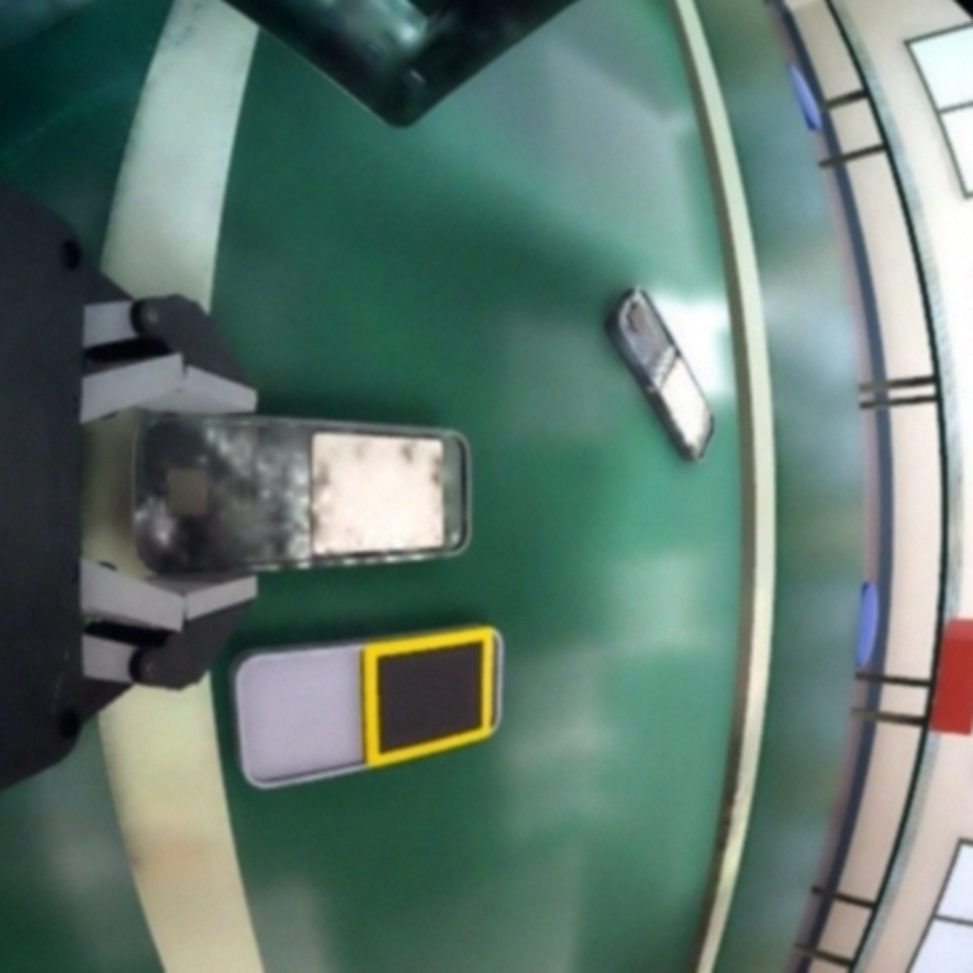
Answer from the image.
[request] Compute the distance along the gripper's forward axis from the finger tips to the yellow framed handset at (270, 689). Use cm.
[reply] 2.2 centimeters
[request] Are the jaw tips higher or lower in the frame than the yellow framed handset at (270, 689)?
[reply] higher
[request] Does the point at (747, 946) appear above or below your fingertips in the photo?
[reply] below
